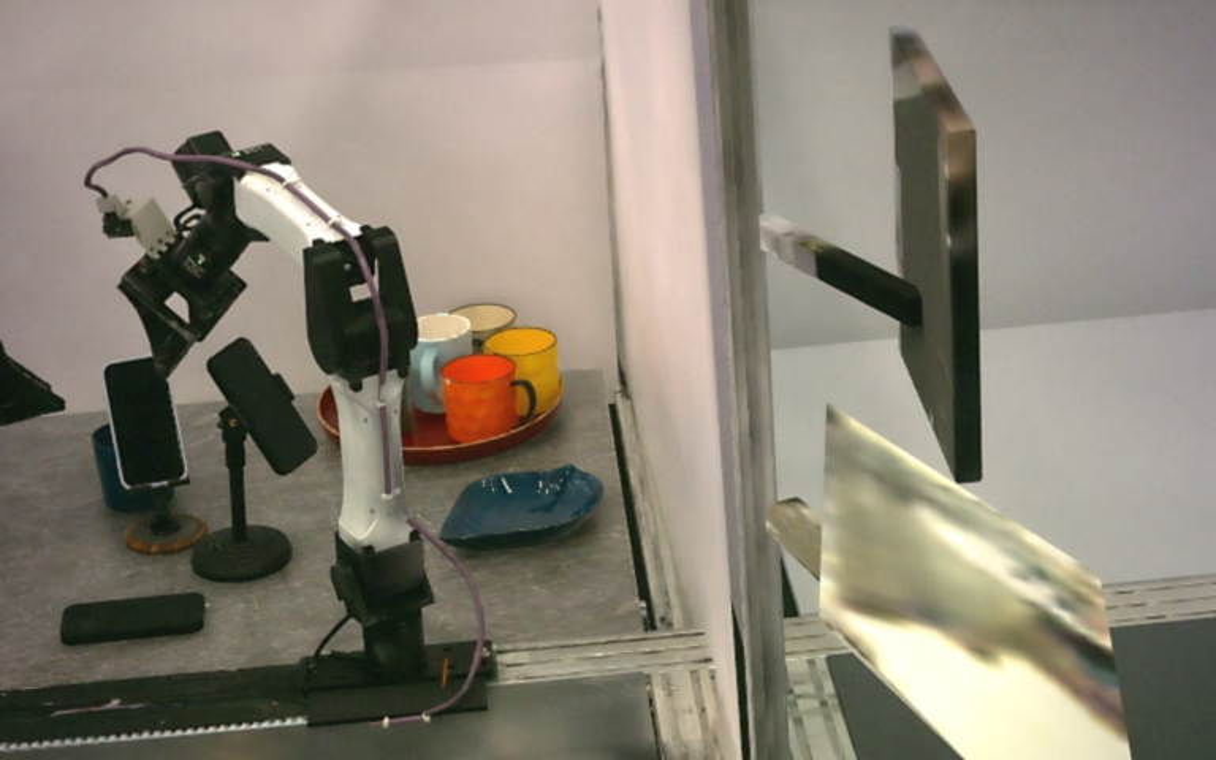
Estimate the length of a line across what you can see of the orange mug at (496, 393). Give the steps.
Real size ≈ 11.3 cm
Edge pixels: (443, 402), (534, 388)
Apparent size = sqrt((534 - 443)^2 + (402 - 388)^2) = 92 px
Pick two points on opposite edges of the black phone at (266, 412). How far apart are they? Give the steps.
Real size ≈ 15.2 cm
Edge pixels: (223, 348), (301, 465)
Apparent size = sqrt((301 - 223)^2 + (465 - 348)^2) = 141 px
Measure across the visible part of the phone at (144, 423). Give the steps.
Real size ≈ 15.2 cm
Edge pixels: (132, 357), (156, 487)
Apparent size = sqrt((156 - 132)^2 + (487 - 357)^2) = 132 px
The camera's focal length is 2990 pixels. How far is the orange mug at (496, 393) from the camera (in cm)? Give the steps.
Depth = focal length * real size / apparent size = 2990 * 11.3 / 92 = 367.2 cm
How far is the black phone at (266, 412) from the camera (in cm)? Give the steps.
Depth = focal length * real size / apparent size = 2990 * 15.2 / 141 = 322.3 cm
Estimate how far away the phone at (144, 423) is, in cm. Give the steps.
Depth = focal length * real size / apparent size = 2990 * 15.2 / 132 = 344.3 cm
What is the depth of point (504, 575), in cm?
324.3
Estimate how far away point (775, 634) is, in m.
2.747
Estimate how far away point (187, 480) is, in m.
3.344
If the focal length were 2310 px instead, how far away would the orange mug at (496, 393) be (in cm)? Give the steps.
Depth = focal length * real size / apparent size = 2310 * 11.3 / 92 = 283.7 cm
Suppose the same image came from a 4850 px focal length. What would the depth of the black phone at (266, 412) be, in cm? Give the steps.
Depth = focal length * real size / apparent size = 4850 * 15.2 / 141 = 522.8 cm
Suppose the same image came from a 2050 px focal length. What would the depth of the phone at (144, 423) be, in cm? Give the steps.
Depth = focal length * real size / apparent size = 2050 * 15.2 / 132 = 236.1 cm
